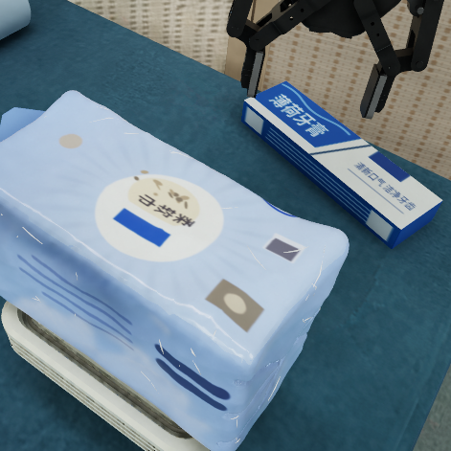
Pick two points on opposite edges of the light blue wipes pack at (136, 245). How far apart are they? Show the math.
True span ≈ 14.1 cm
Edge pixels: (81, 351), (185, 153)
Span in pixels = √((185 − 81)² + (351 − 153)²) = 224 px
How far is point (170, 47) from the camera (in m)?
0.944
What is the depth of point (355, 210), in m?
0.593
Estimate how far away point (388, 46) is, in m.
0.428
